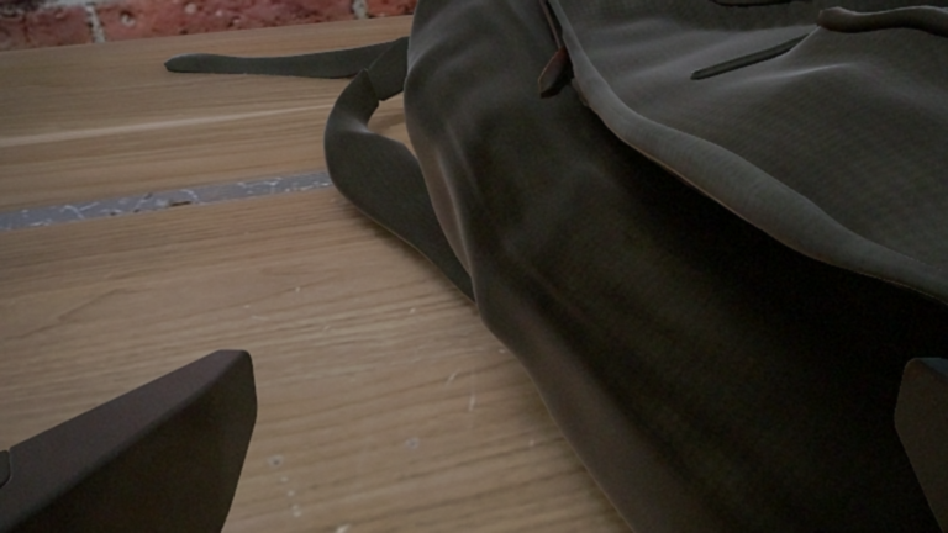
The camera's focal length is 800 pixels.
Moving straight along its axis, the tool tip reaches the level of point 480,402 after 15 cm.
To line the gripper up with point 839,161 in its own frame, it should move 4 cm right and 3 cm up.
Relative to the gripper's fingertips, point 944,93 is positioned 5 cm right, 4 cm up and 2 cm forward.
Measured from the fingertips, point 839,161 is 5 cm away.
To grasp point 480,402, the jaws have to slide left.
